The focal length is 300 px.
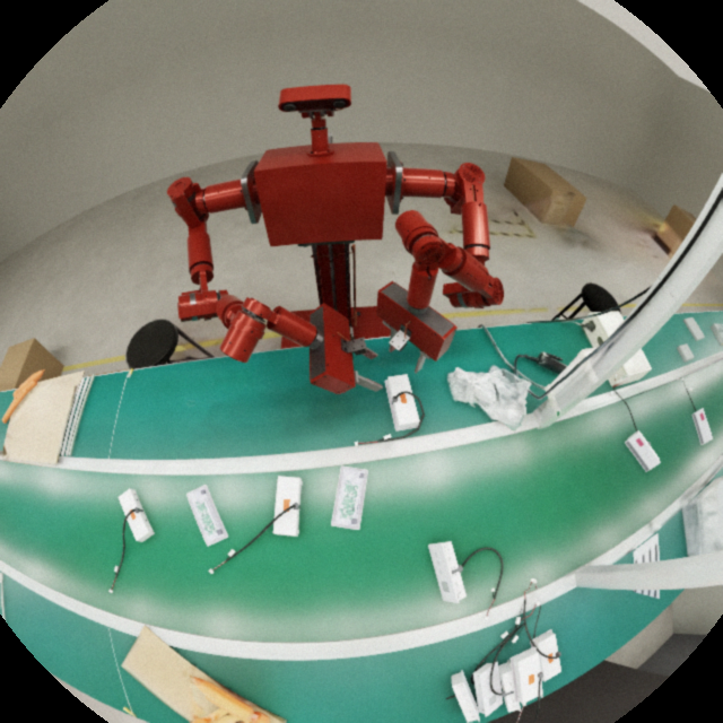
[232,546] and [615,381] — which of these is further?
[615,381]

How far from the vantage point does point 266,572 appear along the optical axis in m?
0.521

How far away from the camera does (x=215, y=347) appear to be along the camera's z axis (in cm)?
178.0

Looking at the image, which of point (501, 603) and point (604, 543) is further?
point (604, 543)

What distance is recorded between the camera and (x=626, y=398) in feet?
2.407

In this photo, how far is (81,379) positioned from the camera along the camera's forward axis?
758 millimetres

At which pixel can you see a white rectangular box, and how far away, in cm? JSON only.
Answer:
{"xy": [140, 530], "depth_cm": 51.6}

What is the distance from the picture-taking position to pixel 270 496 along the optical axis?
616mm

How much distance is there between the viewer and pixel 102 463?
0.609 m

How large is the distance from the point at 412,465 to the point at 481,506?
0.192 meters

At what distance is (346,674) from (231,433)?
2.083 feet

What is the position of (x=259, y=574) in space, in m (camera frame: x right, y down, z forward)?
(-0.220, 0.458, 0.517)

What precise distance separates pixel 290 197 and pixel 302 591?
88.4cm

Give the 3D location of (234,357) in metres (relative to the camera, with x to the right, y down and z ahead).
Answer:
(-0.198, -0.006, 0.445)

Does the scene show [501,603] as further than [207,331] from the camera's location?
No

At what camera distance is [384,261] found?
221.4 cm

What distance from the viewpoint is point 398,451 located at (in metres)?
0.672

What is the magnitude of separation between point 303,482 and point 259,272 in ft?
6.233
